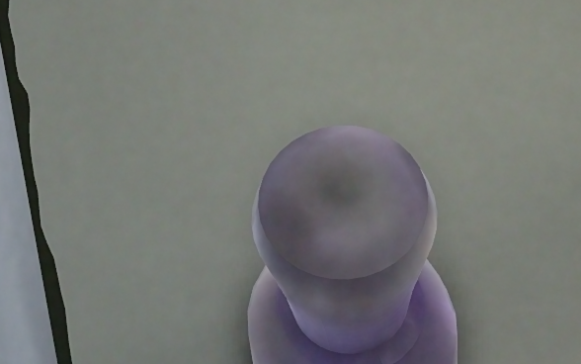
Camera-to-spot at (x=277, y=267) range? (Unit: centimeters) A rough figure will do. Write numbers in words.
forty-one centimetres
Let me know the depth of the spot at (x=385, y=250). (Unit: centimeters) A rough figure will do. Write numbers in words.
forty centimetres
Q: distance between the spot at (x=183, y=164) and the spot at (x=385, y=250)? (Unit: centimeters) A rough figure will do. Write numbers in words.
eight centimetres
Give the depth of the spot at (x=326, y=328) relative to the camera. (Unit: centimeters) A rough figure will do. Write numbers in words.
forty-two centimetres
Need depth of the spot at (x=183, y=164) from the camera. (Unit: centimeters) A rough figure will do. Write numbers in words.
forty-eight centimetres
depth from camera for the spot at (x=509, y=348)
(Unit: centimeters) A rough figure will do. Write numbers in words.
forty-six centimetres
